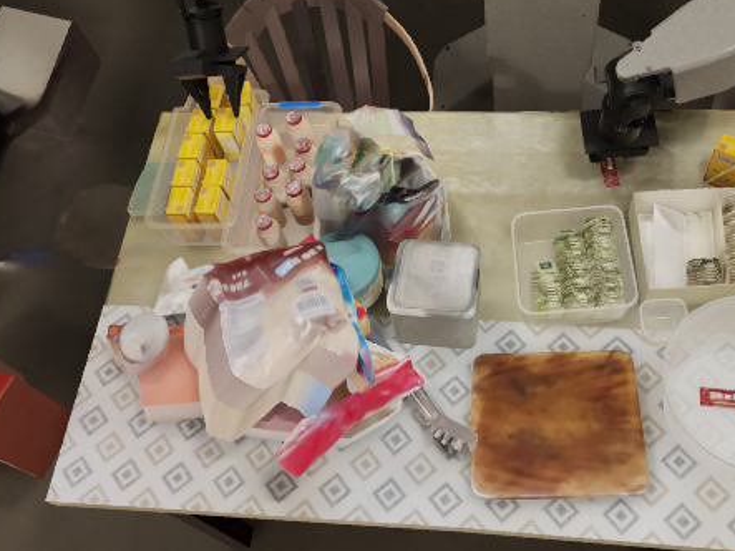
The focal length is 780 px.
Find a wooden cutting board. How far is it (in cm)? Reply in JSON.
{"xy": [540, 435], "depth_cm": 99.9}
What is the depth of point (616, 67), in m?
0.956
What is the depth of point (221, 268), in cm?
98.5
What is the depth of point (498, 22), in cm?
129.6
